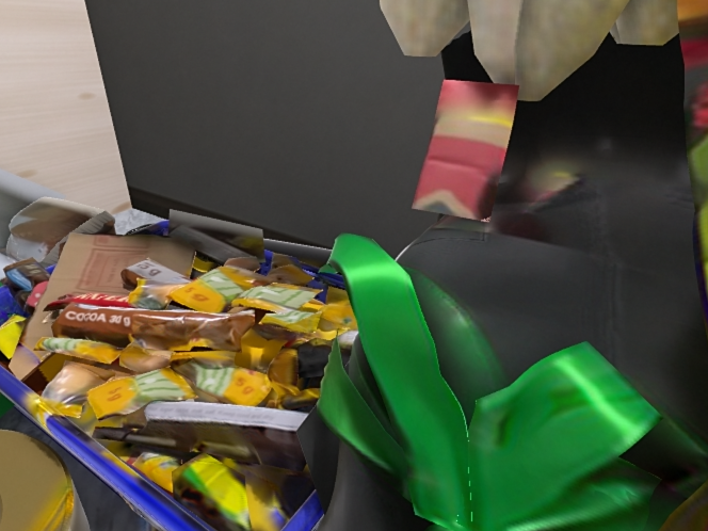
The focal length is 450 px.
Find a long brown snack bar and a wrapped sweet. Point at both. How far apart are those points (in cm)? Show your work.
Long brown snack bar: pixel (190, 332), depth ≈ 26.0 cm
Wrapped sweet: pixel (220, 382), depth ≈ 26.2 cm
Gap across the image ≈ 3.4 cm
Depth gap = 26.2 − 26.0 = 0.2 cm
Straight-line distance = √(gap across the image² + depth gap²) = √(3.4² + 0.2²) = 3.4 cm
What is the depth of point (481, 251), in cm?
14.2
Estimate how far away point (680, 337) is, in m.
0.126
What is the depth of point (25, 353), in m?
0.283
